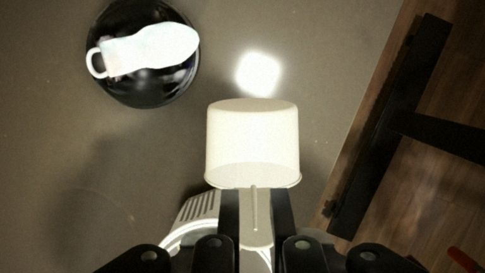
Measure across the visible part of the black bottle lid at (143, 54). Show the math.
True size ≈ 9.4 cm
Edge pixels: (85, 54), (200, 54)
Apparent size = 200 - 85 = 115 px
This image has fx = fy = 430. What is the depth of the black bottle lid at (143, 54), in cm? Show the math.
Distance from the camera = focal length * true size / apparent size = 430 * 9.4 / 115 = 35.1 cm
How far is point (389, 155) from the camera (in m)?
1.26
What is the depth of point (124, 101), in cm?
37.5
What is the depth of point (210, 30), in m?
0.39
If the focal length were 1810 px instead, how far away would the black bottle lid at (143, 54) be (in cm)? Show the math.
Distance from the camera = focal length * true size / apparent size = 1810 * 9.4 / 115 = 147.9 cm
